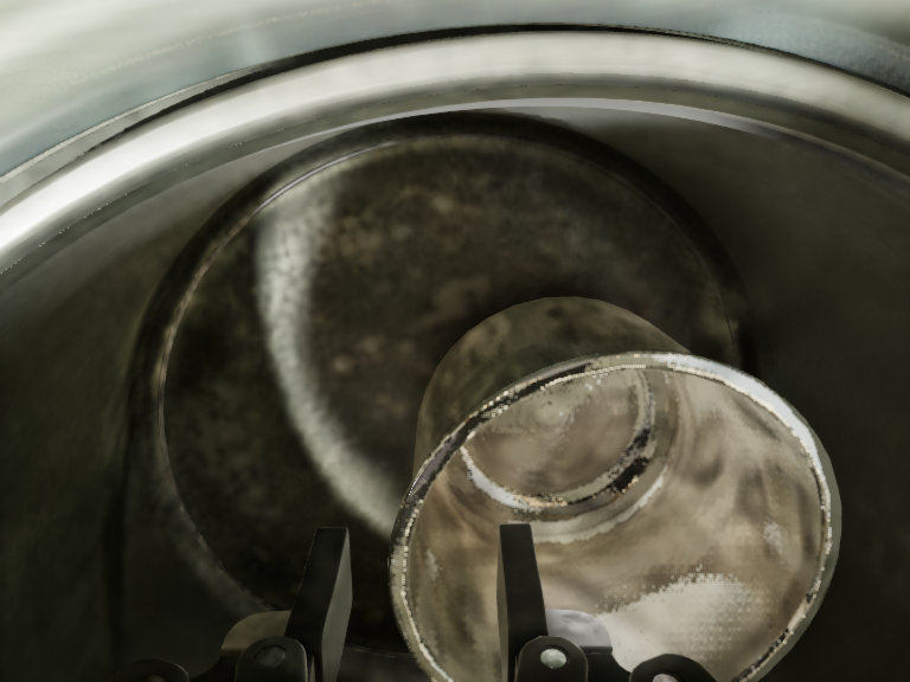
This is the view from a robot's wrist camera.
Aiming the tool tip at point 84,454 without moving forward requires 9.0 centimeters to the left and 1.3 centimeters up.
Looking down the gripper's axis, the fingertips are behind point 184,525 by 6.3 centimeters.
Relative to the end effector, point 582,463 falls on the right.
